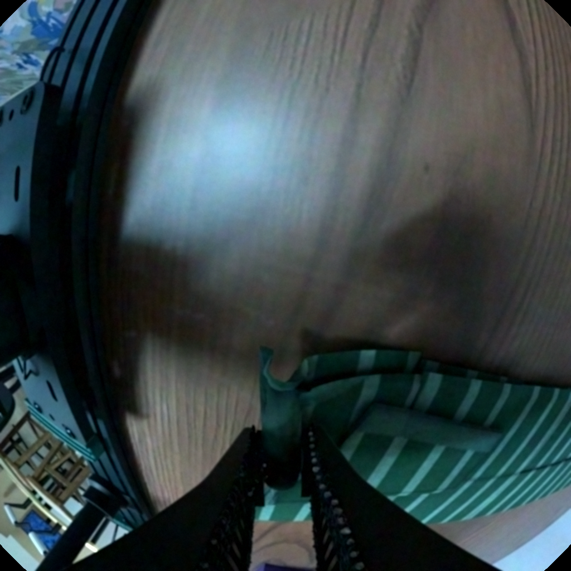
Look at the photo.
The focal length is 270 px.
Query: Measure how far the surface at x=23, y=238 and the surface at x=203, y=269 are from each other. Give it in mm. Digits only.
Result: 86
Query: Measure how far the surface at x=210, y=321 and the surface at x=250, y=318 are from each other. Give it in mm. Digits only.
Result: 20
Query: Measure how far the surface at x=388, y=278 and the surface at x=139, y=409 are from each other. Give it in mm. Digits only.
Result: 171
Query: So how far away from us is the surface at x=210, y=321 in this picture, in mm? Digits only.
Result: 119
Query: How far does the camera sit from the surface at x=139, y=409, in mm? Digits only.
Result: 148
